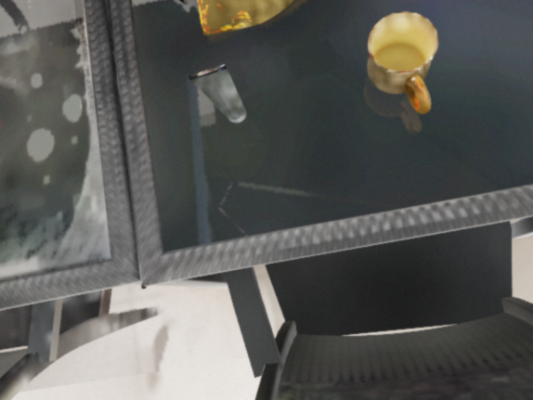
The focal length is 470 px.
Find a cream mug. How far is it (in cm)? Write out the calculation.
Position in the image: (409, 34)
Opposite edges: (396, 93), (406, 12)
Apparent size = sqrt((406 - 396)^2 + (93 - 12)^2) = 82 px
Physical size ≈ 11.5 cm
Depth = focal length * physical size / apparent size = 470 * 11.5 / 82 = 65.9 cm
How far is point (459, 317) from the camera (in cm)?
93.8
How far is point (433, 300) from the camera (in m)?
0.96
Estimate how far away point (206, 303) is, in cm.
145.5
